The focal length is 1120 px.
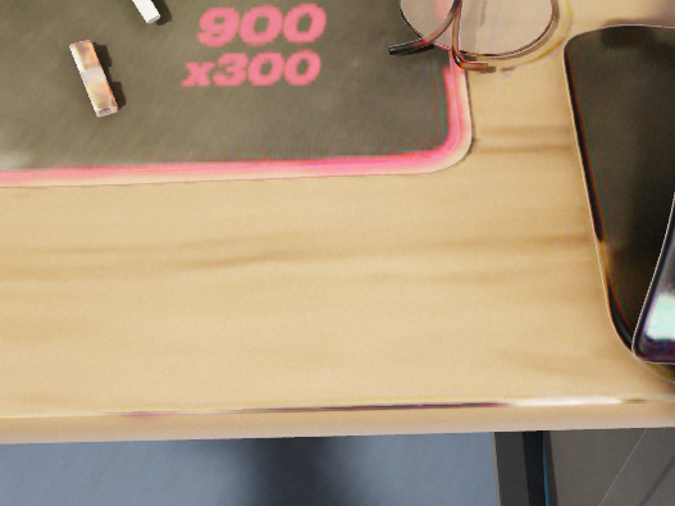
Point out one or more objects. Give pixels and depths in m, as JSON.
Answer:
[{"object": "round eyeglasses", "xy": [493, 24], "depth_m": 0.471}, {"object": "white cord", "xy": [145, 9], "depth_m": 0.469}]

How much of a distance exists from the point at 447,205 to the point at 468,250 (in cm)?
2.1

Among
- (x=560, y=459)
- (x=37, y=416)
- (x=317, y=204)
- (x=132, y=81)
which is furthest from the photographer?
(x=560, y=459)

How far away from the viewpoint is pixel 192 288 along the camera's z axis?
413 millimetres

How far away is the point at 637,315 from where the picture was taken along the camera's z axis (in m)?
0.399

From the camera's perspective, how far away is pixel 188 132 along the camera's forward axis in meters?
0.447

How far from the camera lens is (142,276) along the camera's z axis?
0.416m

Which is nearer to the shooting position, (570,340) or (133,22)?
(570,340)

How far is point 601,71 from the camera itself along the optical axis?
456 mm

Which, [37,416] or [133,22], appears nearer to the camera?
[37,416]

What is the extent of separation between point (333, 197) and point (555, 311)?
0.095m

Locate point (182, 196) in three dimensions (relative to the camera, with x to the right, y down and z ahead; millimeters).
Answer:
(-60, -22, 434)

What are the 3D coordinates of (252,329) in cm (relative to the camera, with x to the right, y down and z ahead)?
(-3.0, 2.8, 40.4)

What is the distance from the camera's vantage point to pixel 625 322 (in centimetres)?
39.7

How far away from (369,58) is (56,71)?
12.9 centimetres

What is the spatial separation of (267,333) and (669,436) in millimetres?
207

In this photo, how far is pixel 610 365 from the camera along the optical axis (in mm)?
396

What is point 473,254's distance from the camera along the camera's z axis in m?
0.420
